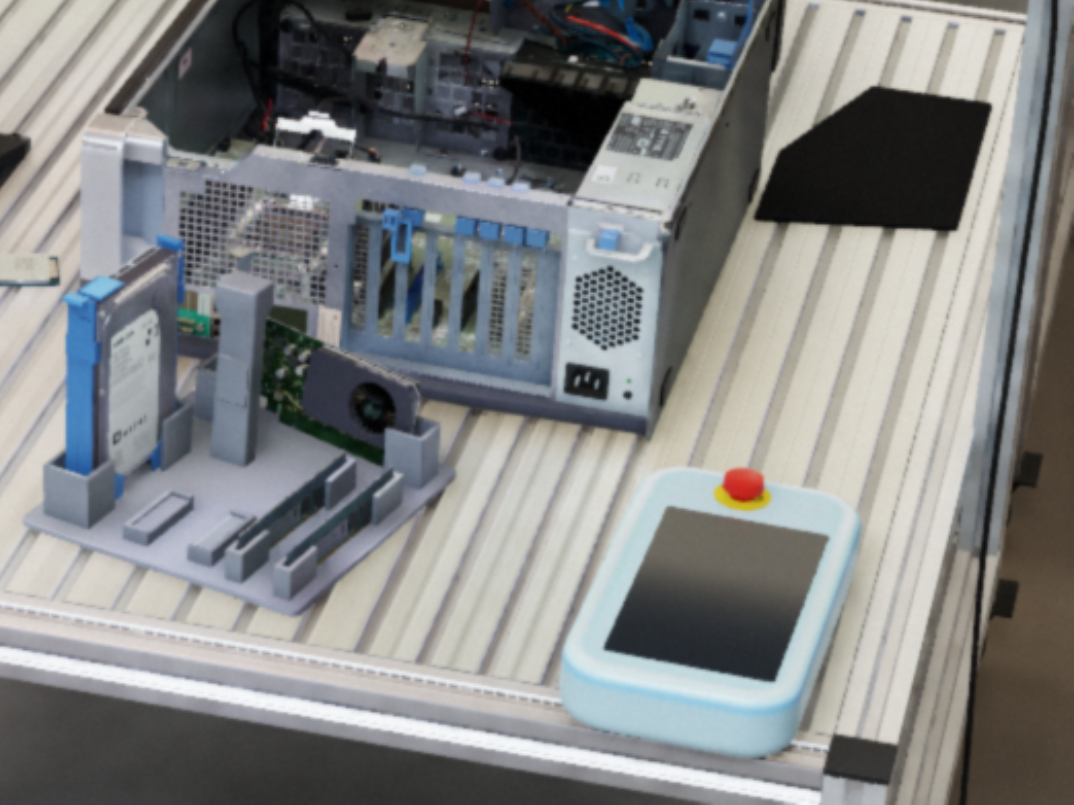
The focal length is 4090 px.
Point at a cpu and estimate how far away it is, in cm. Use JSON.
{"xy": [1, 266], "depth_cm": 300.9}
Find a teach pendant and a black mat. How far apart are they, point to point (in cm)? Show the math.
Teach pendant: at (679, 575), depth ≈ 259.4 cm
Black mat: at (828, 178), depth ≈ 321.4 cm
Offset in the image plane ≈ 31.3 cm
Depth offset = 321.4 - 259.4 = 62.0 cm
Total distance = sqrt(offset in the image plane^2 + depth offset^2) = sqrt(31.3^2 + 62.0^2) = 69.5 cm
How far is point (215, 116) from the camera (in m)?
3.14
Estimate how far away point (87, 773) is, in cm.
334.1
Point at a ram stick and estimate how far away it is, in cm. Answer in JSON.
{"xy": [274, 521], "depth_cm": 267.1}
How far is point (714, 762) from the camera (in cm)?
250.9
